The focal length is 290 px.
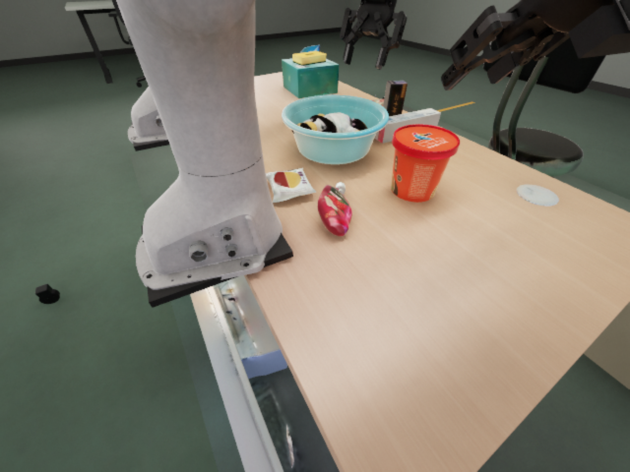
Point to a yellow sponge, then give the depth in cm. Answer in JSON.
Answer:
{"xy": [309, 56], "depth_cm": 96.2}

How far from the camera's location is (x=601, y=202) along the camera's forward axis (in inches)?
21.79

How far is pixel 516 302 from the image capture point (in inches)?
15.30

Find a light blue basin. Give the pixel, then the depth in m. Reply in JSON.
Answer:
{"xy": [330, 149], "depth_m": 0.617}

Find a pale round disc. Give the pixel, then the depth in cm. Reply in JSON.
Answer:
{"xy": [535, 194], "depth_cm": 57.0}

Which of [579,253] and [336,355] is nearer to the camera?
[336,355]

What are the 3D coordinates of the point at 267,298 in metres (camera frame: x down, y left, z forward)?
(0.085, 0.065, 0.395)

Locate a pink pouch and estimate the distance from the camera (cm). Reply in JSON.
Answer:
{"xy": [342, 213], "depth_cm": 48.0}

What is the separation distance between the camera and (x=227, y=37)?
0.230 metres

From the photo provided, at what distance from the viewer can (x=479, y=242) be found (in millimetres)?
474

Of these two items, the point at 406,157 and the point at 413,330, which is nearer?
the point at 413,330

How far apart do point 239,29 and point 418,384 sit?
14.83 inches

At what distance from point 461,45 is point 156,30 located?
31.2 centimetres

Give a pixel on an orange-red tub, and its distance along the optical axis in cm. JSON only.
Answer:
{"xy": [407, 184], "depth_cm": 53.5}

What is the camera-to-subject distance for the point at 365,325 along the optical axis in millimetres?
364

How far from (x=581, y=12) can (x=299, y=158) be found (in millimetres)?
505

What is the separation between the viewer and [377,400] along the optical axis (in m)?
0.301

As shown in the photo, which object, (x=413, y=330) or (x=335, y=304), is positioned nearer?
(x=413, y=330)

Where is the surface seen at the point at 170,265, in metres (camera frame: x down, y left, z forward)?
(0.041, 0.197, 0.396)

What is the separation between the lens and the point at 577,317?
37.2 centimetres

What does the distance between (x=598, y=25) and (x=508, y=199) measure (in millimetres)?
376

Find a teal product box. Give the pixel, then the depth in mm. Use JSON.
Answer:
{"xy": [309, 87], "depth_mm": 987}

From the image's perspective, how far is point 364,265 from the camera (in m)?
0.437
